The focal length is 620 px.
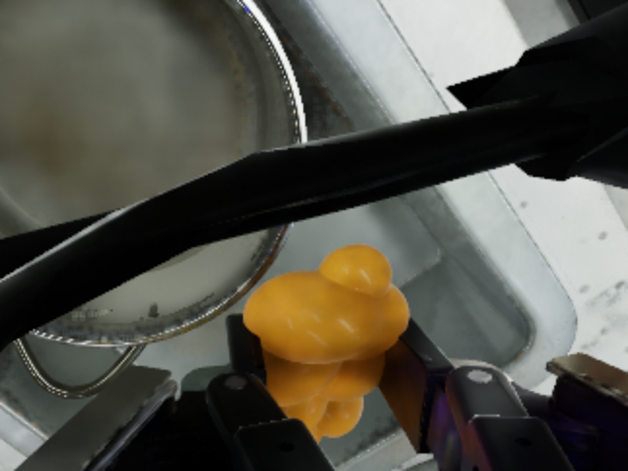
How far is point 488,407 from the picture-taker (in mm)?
117

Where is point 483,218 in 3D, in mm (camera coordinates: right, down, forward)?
(50, -4, 205)

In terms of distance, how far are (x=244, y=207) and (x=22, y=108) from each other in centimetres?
21.2

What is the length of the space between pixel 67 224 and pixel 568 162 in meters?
0.04

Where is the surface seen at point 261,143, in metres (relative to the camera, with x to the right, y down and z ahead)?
(-0.021, -0.034, 0.244)

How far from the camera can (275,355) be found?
6.04 inches

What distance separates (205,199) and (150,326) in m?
0.18

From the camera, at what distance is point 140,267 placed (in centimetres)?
4.6

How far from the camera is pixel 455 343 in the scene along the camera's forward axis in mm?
251

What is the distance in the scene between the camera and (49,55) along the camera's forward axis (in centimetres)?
22.1

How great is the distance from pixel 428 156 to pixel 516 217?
0.17m

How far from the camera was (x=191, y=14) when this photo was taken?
226 mm

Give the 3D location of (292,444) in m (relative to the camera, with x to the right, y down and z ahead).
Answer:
(-0.003, 0.032, 0.094)

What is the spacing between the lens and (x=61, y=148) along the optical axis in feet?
0.77

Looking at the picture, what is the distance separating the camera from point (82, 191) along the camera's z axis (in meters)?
0.24

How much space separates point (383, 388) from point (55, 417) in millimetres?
130

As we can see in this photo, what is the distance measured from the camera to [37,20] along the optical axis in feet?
0.71
